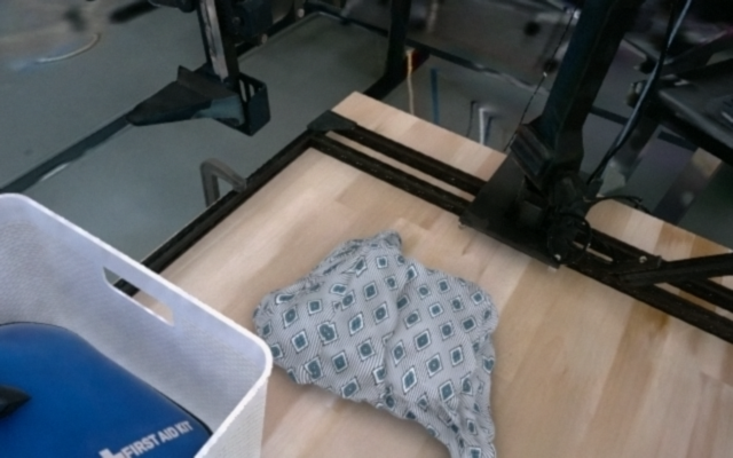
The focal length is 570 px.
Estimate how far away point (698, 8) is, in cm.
112.7
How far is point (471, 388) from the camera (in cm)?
56.9
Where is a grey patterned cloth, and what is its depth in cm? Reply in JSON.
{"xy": [393, 345], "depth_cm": 57.4}
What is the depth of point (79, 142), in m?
2.138
